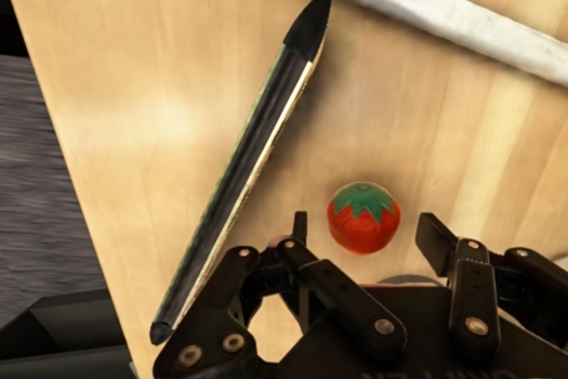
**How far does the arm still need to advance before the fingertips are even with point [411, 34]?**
2.0 cm

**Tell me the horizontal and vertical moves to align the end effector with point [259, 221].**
left: 6.9 cm; down: 0.9 cm

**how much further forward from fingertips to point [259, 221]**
2.1 cm

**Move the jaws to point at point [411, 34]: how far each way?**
right: 2.6 cm; up: 10.3 cm

